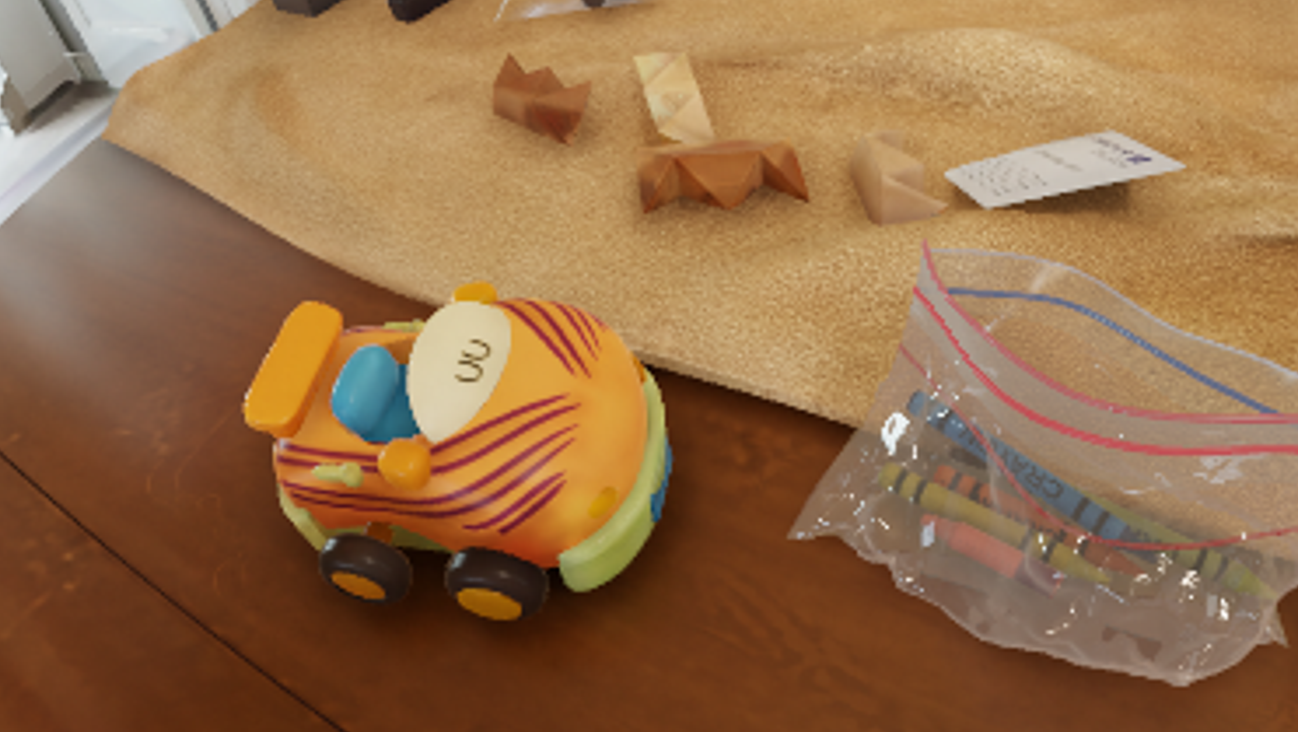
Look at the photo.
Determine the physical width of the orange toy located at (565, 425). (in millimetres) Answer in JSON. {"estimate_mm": 115}
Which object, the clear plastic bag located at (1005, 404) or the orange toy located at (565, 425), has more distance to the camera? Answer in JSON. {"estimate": "orange toy"}
